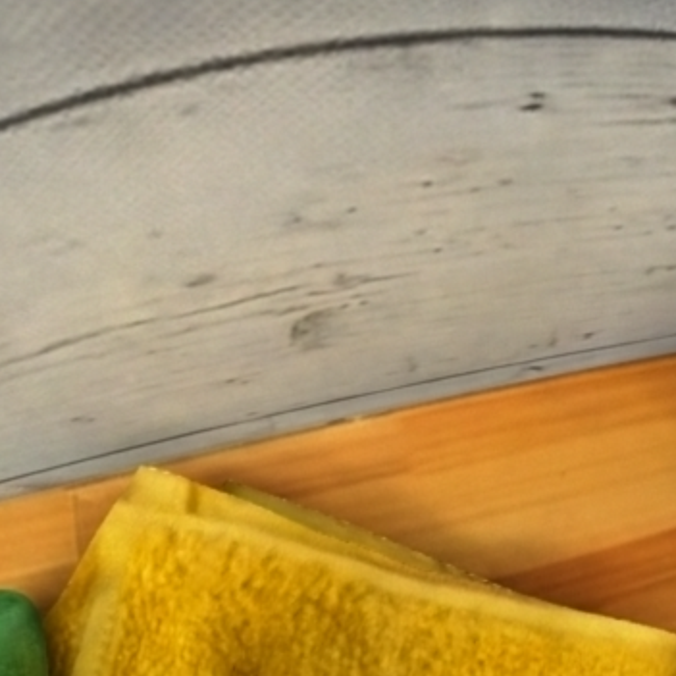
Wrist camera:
How far does the spot at (x=403, y=237) sit from the spot at (x=459, y=438) in inches? Return JSON.
Answer:
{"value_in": 3.2}
From this vantage point, how far off is the spot at (x=395, y=515) in inches? Return JSON.
Answer:
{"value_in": 6.8}
What's the distance to the spot at (x=124, y=141) from the camera position in inches? Return JSON.
Answer:
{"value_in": 3.3}
Compared with the spot at (x=62, y=247), is the spot at (x=232, y=505) farther from the camera? Return JSON.
Answer:
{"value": true}
